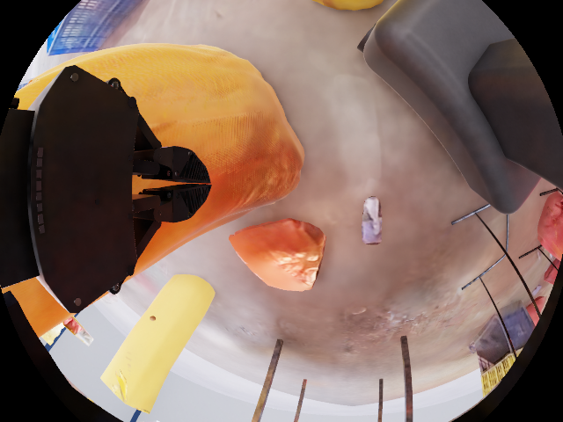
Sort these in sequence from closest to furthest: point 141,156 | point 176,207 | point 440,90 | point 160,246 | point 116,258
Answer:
point 116,258 → point 141,156 → point 176,207 → point 160,246 → point 440,90

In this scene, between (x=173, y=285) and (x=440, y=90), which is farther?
(x=173, y=285)

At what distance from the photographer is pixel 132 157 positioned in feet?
0.214

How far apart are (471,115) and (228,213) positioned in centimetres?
40.4

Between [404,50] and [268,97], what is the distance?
0.286 metres

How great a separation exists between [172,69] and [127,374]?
37.54 inches

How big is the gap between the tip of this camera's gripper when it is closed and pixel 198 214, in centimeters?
4.9

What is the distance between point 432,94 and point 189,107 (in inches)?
13.17

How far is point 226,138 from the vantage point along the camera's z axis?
0.755 ft

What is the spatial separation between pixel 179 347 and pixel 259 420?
57.3 centimetres

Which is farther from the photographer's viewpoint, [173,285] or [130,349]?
[173,285]

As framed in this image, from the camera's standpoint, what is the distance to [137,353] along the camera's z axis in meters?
0.510

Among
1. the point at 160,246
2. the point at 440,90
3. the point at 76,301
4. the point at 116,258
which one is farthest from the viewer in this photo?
the point at 440,90

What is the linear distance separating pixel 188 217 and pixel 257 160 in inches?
7.05

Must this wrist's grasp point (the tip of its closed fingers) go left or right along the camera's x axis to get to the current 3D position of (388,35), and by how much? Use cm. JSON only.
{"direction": "right", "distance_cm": 22.8}

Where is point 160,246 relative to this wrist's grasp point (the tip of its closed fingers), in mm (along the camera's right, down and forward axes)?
(-39, 60, -8)

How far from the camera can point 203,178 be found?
0.163m

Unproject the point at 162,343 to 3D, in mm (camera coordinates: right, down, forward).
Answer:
(-491, 546, 598)

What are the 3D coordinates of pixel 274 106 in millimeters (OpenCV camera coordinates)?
(-16, -225, 394)

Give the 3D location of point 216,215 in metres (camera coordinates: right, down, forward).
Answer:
(-0.085, 0.006, 0.255)

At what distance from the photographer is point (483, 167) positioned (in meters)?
0.223

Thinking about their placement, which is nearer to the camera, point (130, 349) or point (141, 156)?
point (141, 156)

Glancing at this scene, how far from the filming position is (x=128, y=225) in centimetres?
6.7

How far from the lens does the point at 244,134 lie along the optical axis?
27.2cm

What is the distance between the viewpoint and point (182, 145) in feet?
0.546

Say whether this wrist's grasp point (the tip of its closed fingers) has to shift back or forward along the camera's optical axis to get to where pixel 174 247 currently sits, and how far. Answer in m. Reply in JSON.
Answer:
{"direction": "forward", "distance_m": 0.066}

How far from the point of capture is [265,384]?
80.4cm
